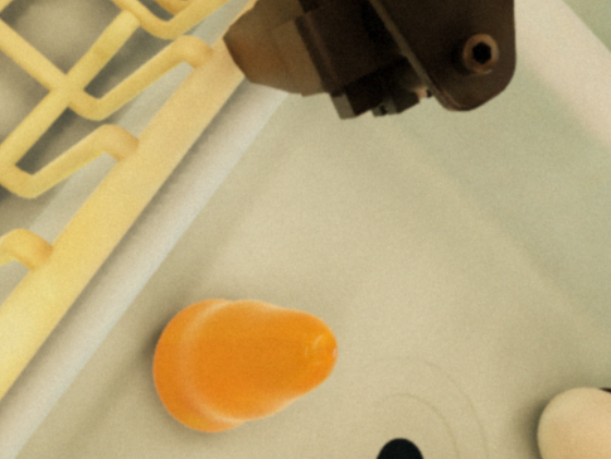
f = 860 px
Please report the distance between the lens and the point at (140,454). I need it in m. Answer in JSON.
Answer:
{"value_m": 0.207}
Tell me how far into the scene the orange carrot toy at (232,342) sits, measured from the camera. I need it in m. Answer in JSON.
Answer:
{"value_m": 0.184}
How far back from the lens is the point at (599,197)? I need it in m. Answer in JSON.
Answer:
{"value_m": 0.242}
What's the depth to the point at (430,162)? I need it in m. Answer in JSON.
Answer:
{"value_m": 0.265}
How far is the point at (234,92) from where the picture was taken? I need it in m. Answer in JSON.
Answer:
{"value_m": 0.172}
